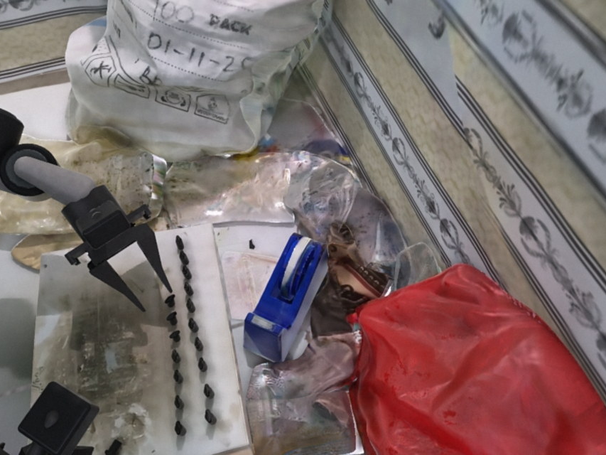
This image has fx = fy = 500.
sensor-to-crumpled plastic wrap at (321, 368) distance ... 67.1 cm
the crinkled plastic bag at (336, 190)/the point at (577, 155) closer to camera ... The point at (577, 155)
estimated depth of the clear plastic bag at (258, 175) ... 85.0 cm
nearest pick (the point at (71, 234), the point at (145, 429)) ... The point at (145, 429)
